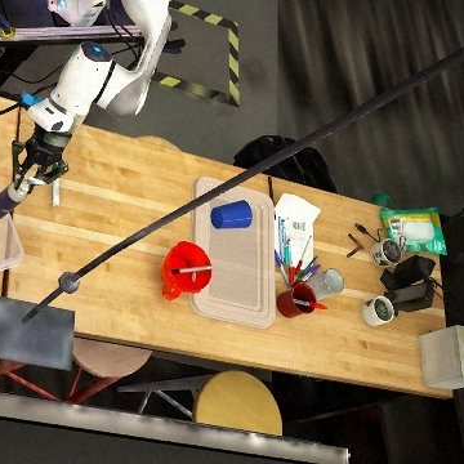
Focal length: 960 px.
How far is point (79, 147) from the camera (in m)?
2.620
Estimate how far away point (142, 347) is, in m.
2.559
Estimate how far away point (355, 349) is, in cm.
286.2
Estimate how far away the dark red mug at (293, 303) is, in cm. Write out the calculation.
Real size ≈ 11.3 cm
Edge pixels: (281, 313), (312, 290)
Size in the image = √((312 - 281)² + (313 - 290)²) = 39 px
Depth = focal length · real size / size in the image = 960 · 11.3 / 39 = 278.2 cm
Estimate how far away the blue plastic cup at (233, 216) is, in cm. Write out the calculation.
Real size ≈ 11.4 cm
Edge pixels: (211, 222), (251, 212)
Size in the image = √((251 - 211)² + (222 - 212)²) = 41 px
Depth = focal length · real size / size in the image = 960 · 11.4 / 41 = 266.9 cm
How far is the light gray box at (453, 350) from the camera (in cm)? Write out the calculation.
Real size ≈ 19.7 cm
Edge pixels: (450, 326), (458, 387)
Size in the image = √((458 - 450)² + (387 - 326)²) = 62 px
Depth = focal length · real size / size in the image = 960 · 19.7 / 62 = 305.0 cm
